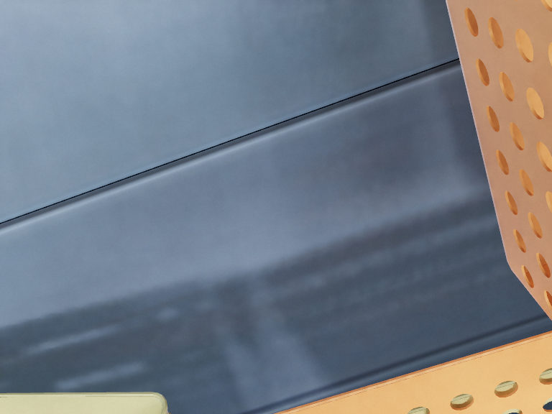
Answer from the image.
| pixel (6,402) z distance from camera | 0.26 meters |
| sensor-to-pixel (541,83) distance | 0.15 meters |
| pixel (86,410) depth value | 0.25 meters |
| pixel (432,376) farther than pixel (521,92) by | 0.05 meters |
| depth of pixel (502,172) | 0.20 meters |
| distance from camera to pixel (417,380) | 0.21 meters |
